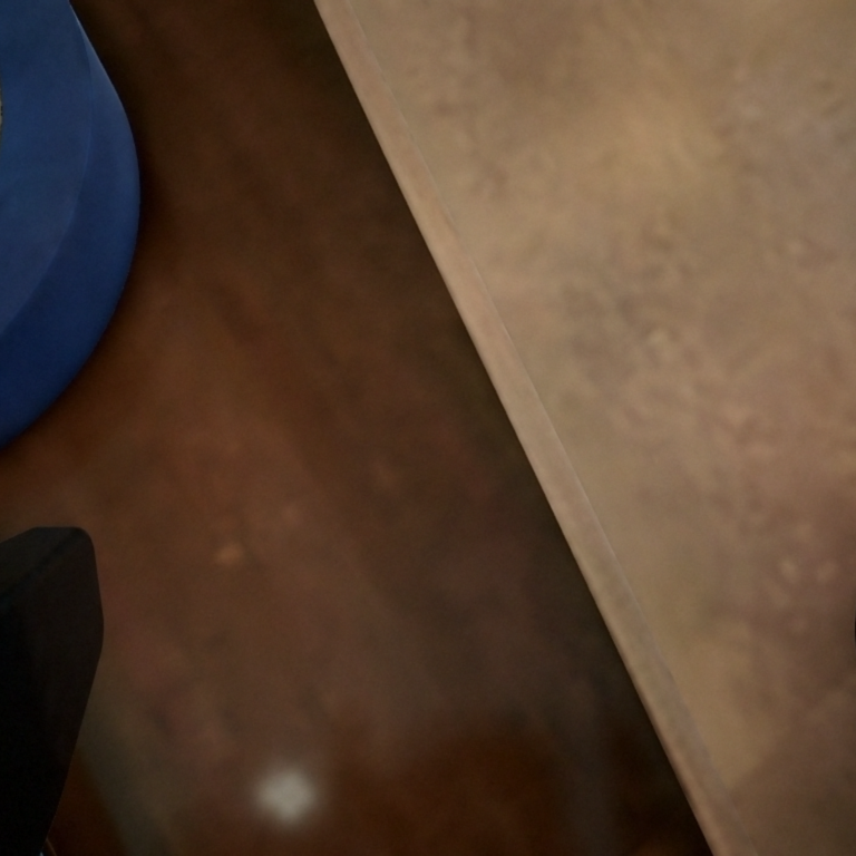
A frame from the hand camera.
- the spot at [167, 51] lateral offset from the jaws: 56 mm left.
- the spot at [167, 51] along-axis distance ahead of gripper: 151 mm.
